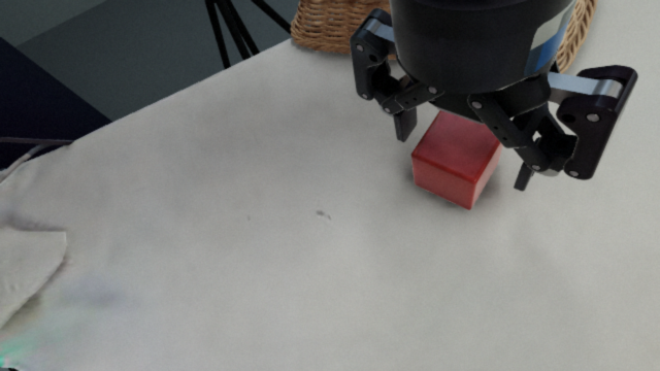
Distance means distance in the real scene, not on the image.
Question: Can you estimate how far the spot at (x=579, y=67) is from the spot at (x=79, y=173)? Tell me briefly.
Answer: Looks like 0.525 meters.

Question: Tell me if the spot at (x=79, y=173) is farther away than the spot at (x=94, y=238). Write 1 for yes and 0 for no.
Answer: 1

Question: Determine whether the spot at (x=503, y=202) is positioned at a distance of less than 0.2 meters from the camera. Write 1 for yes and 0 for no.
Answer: 0

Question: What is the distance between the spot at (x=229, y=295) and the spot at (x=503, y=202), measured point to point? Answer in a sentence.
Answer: It comes to 0.234 meters.

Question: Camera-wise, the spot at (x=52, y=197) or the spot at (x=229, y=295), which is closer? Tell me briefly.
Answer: Going with the spot at (x=229, y=295).

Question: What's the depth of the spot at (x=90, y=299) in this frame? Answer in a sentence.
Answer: It's roughly 0.307 meters from the lens.

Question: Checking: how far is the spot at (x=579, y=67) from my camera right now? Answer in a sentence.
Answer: It's roughly 0.314 meters from the lens.

